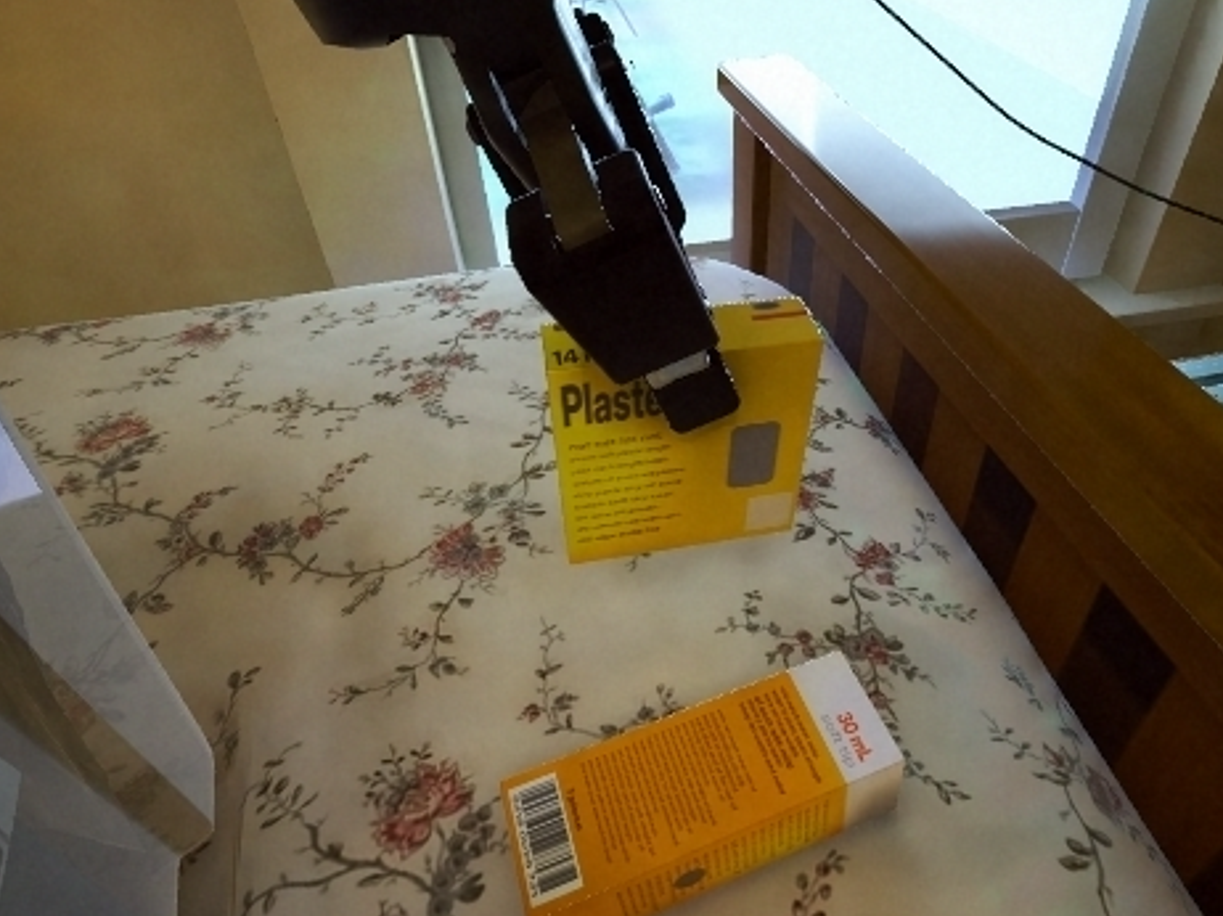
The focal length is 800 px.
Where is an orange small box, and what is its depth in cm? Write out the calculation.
Position in the image: (784, 753)
Edge pixels: (519, 875), (878, 715)
Span in the image = √((878 − 519)² + (875 − 715)²) = 393 px
Real span ≈ 13.7 cm
Depth = focal length × real span / span in the image = 800 × 13.7 / 393 = 27.9 cm
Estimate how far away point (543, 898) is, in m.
0.260
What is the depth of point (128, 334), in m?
0.583
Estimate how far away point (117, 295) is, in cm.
86.0
